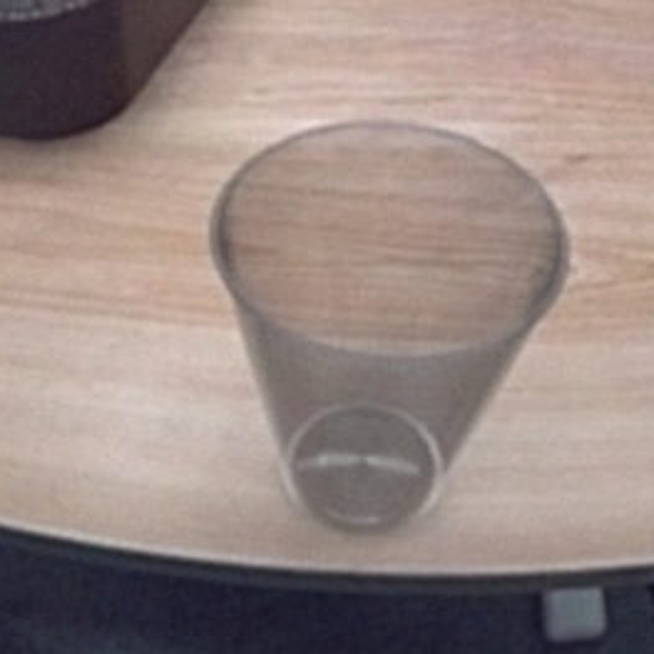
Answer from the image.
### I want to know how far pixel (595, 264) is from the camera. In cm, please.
26.9 centimetres or so.

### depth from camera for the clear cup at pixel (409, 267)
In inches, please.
Roughly 7.5 inches from the viewpoint.

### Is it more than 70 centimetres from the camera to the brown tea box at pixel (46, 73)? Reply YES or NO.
NO

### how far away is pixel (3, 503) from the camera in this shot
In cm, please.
Roughly 19.9 centimetres.

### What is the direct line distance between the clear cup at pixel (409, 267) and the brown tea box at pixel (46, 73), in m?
0.192 metres or so.

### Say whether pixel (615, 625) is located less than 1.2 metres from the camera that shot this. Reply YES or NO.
YES

